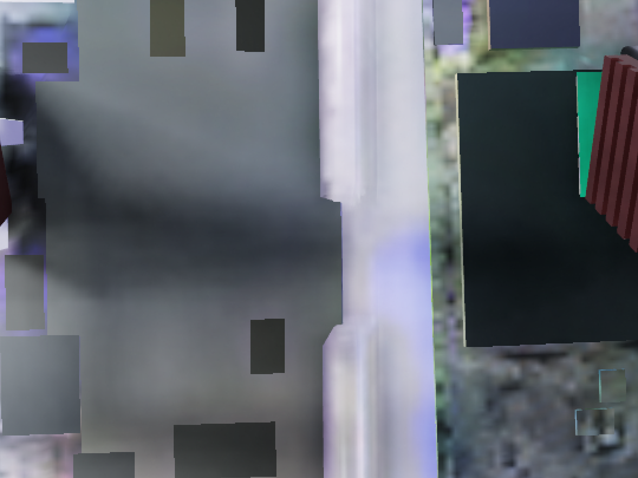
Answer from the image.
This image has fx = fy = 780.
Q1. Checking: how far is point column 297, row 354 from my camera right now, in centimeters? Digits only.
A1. 11.9

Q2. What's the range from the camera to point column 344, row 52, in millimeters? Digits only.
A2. 115

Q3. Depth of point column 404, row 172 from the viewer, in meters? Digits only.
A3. 0.123

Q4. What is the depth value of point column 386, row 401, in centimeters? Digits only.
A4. 12.4

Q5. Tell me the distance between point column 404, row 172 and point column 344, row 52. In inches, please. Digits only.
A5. 0.8

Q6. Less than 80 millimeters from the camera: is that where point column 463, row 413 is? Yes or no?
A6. No

